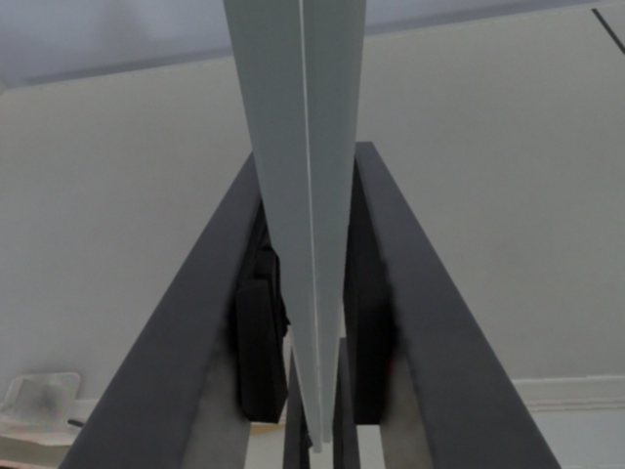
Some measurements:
depth from camera for the flat panel seen at (x=279, y=98)
Roughly is fine. Answer: approximately 1 inch
What's the depth to the spot at (x=501, y=447)? Roughly is fine. Answer: approximately 1 inch
Depth reading at the spot at (x=42, y=441)? Roughly is fine. Answer: approximately 12 inches
Could you estimate how far the spot at (x=298, y=342) is from the camera? Roughly is fine. Answer: approximately 3 inches
